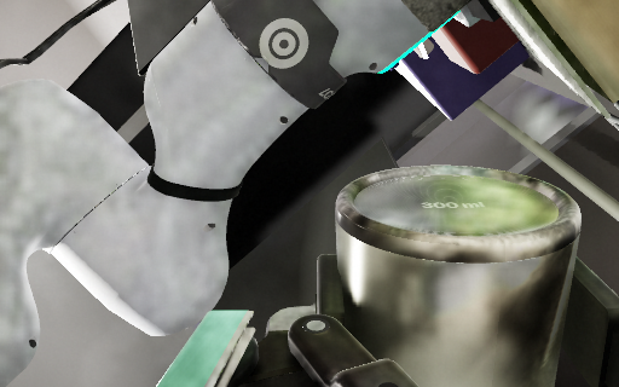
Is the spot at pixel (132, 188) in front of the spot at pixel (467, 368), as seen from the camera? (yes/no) no
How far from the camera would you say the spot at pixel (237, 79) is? about 38.3 centimetres
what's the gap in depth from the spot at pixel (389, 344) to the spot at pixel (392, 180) about 3.2 centimetres
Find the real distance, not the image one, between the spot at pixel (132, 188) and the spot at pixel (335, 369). about 36.6 centimetres
